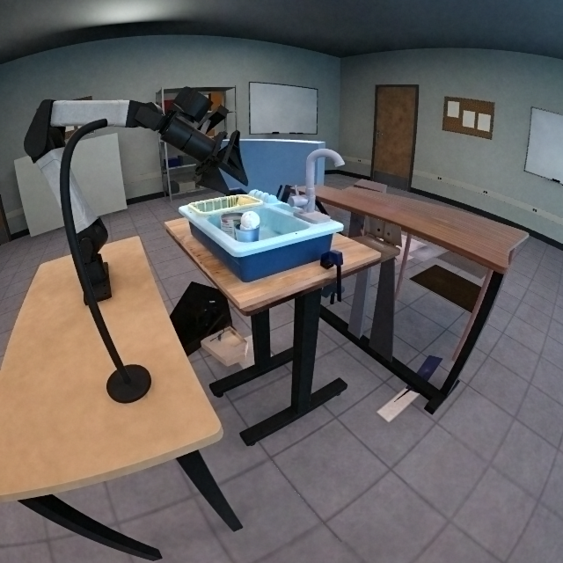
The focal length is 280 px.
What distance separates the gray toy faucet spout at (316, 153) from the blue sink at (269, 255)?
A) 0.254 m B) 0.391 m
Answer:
A
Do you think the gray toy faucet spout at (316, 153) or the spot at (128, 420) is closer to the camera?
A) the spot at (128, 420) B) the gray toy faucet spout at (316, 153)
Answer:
A
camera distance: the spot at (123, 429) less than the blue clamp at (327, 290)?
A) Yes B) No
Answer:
A
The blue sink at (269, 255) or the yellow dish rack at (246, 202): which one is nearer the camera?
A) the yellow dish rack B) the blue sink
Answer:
B
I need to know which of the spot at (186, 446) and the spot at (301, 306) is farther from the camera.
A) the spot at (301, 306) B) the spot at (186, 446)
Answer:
A
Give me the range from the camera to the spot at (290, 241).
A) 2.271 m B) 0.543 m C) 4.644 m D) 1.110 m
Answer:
B
